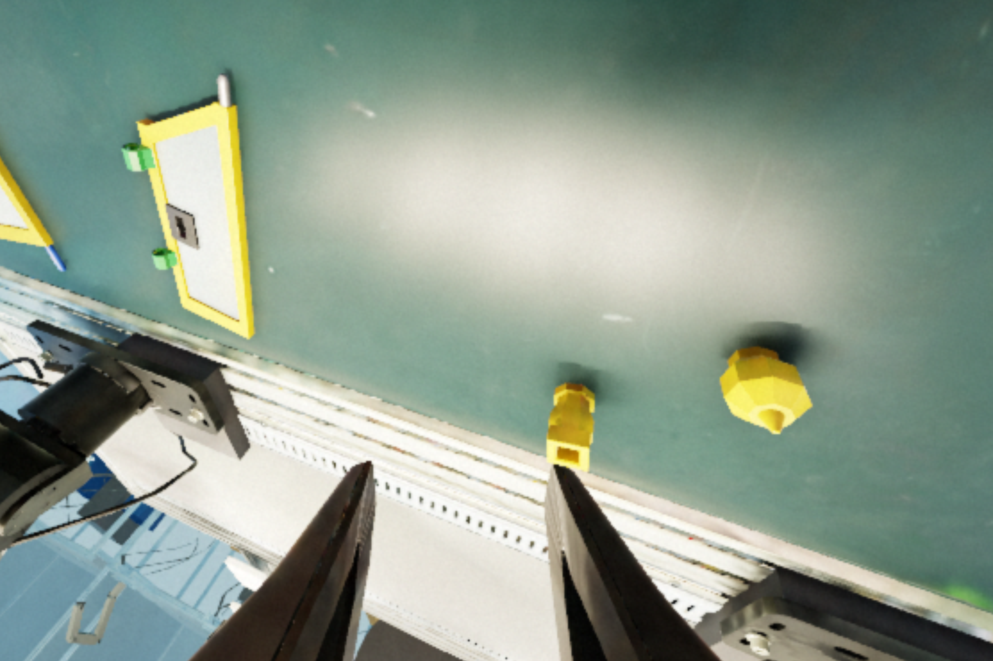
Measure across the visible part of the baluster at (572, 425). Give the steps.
Actual size ≈ 2.1 cm
Edges: (548, 423), (592, 428)
Size in the image = sqrt((592 - 548)^2 + (428 - 423)^2) = 44 px
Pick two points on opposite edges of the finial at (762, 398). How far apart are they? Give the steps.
Actual size ≈ 2.5 cm
Edges: (751, 421), (781, 361)
Size in the image = sqrt((781 - 751)^2 + (421 - 361)^2) = 67 px
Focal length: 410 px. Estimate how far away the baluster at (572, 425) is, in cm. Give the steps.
Distance = focal length * actual size / size in the image = 410 * 2.1 / 44 = 19.6 cm
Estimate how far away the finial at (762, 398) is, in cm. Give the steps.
Distance = focal length * actual size / size in the image = 410 * 2.5 / 67 = 15.3 cm
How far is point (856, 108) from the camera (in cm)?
11.5
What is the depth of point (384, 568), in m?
0.517
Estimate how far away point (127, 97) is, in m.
0.207
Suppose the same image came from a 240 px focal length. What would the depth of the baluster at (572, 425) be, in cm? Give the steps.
Distance = focal length * actual size / size in the image = 240 * 2.1 / 44 = 11.5 cm
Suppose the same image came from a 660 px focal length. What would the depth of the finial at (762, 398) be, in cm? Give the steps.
Distance = focal length * actual size / size in the image = 660 * 2.5 / 67 = 24.6 cm
